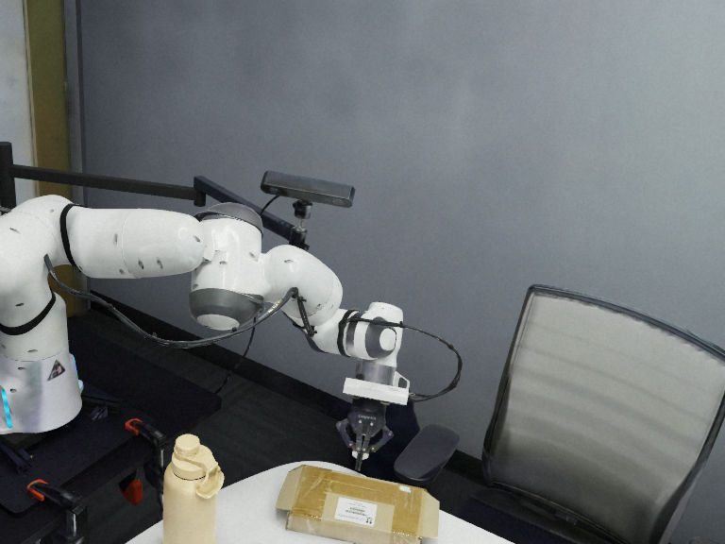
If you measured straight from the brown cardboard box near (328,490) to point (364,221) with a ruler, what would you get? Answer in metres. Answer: ~1.31 meters
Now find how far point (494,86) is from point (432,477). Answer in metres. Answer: ~1.20 meters
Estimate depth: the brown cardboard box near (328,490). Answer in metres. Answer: ~1.39 meters
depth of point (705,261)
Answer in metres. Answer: ~2.03 meters
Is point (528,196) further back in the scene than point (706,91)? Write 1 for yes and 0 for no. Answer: 1
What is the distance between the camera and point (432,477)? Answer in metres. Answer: ~1.62 meters
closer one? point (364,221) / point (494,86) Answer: point (494,86)
